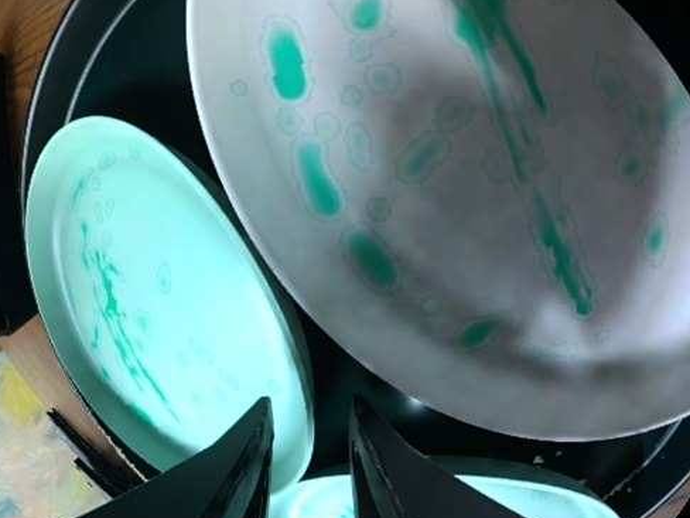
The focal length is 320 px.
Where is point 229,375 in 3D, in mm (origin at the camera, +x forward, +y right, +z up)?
(110, -43, -45)

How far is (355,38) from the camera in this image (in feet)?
0.19

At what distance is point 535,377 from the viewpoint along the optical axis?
75 millimetres

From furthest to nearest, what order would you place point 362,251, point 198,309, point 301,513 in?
1. point 301,513
2. point 198,309
3. point 362,251

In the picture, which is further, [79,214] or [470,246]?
[79,214]

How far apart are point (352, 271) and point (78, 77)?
0.500 ft

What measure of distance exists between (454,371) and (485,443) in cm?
4.6

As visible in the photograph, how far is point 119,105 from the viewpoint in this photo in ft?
0.31

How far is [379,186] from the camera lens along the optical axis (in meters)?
0.07

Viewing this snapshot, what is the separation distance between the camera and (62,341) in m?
0.14

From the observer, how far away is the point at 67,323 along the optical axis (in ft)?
0.47

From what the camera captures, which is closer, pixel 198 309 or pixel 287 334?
pixel 287 334

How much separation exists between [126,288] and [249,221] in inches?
3.51

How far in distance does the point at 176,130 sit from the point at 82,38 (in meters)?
0.08

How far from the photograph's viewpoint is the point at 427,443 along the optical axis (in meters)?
0.10

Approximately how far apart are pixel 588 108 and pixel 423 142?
3.9 centimetres

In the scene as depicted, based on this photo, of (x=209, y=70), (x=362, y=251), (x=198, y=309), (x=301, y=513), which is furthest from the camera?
(x=301, y=513)

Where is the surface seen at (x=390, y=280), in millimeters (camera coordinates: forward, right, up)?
(83, 12, -6)

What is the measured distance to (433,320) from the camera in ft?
0.27

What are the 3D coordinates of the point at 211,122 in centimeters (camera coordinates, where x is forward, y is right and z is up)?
(6.3, -3.0, 3.1)

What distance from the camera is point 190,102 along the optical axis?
0.09 metres

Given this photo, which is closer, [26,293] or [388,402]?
[388,402]

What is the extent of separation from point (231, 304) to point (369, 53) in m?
0.08
